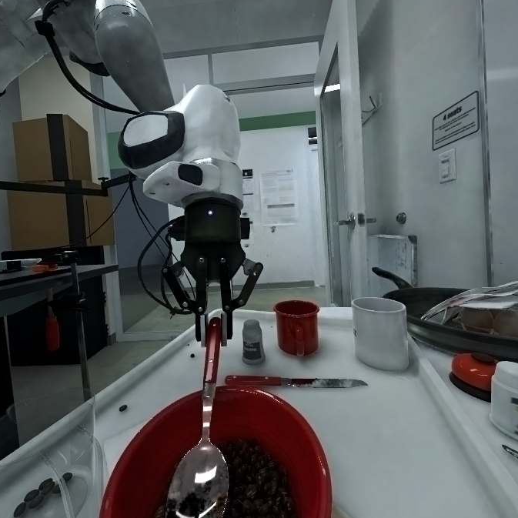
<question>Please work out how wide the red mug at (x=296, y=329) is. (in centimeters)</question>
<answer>About 7.8 cm</answer>
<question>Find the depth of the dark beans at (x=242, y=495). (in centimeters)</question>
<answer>About 18.3 cm</answer>
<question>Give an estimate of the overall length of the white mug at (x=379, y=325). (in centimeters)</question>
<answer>About 12.2 cm</answer>
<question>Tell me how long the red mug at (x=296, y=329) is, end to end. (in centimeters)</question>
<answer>About 11.2 cm</answer>
